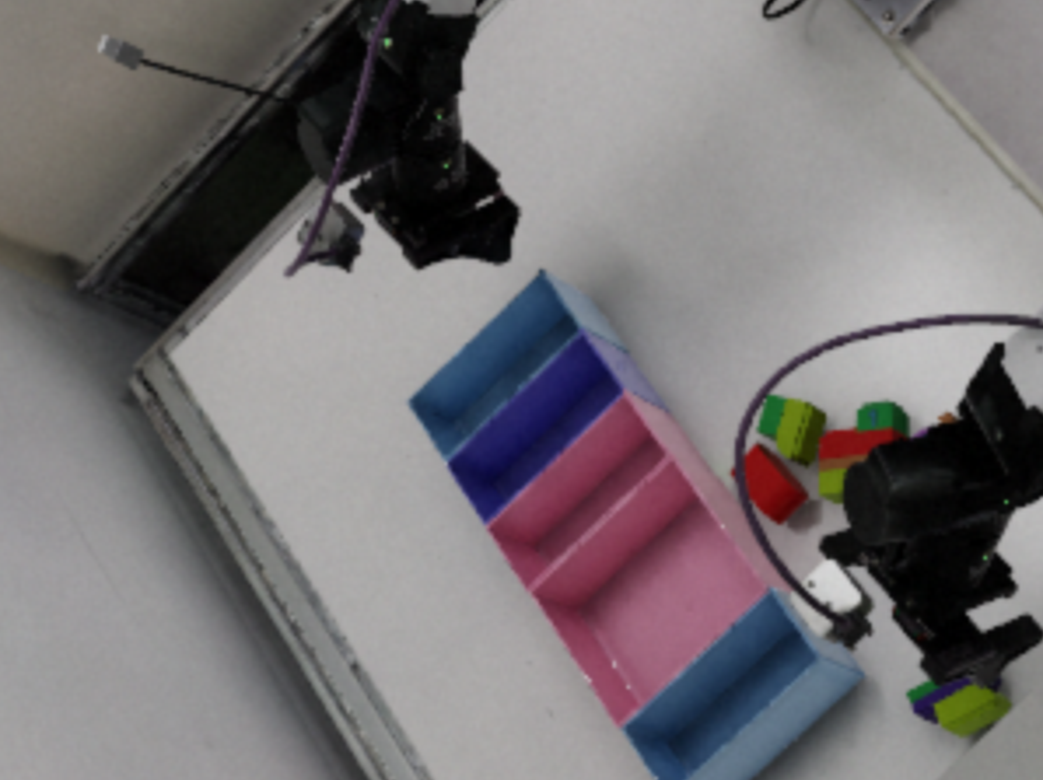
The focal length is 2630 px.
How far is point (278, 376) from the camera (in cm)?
242.5
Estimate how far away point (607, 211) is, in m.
2.299
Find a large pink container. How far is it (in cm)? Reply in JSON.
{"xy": [638, 575], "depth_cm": 216.7}
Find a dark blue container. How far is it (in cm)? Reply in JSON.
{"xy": [579, 379], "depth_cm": 222.5}
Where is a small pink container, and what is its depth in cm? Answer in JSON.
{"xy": [579, 477], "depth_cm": 219.0}
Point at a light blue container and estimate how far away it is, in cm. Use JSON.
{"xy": [540, 323], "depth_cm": 227.0}
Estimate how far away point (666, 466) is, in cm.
210.7
